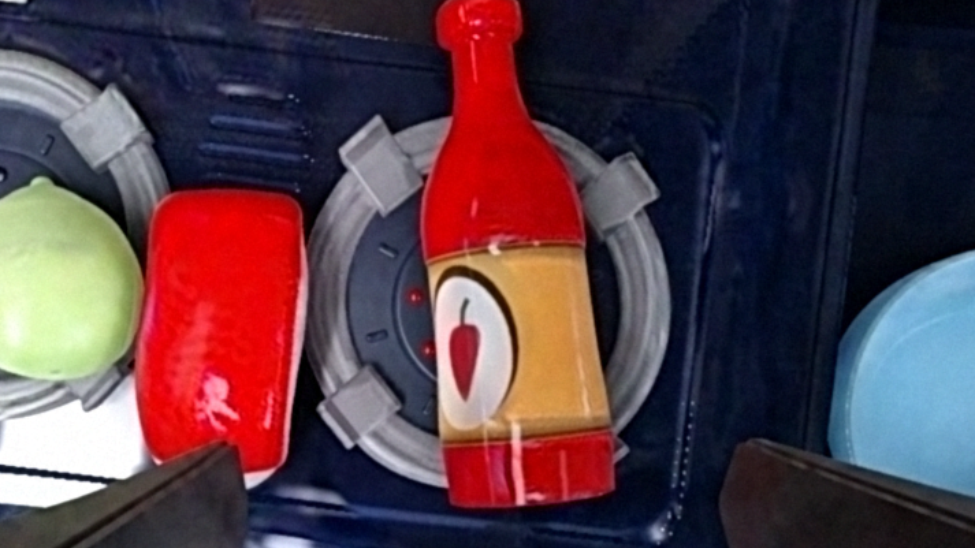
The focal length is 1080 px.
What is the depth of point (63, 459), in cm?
23.2
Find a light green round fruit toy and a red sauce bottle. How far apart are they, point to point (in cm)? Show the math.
Light green round fruit toy: at (67, 287), depth ≈ 19.4 cm
Red sauce bottle: at (538, 305), depth ≈ 19.9 cm
Difference across the image ≈ 8.5 cm
Depth difference = 19.9 − 19.4 = 0.5 cm
Total distance = √(difference across the image² + depth difference²) = √(8.5² + 0.5²) = 8.5 cm
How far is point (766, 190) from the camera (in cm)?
23.7
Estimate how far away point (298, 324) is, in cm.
20.9
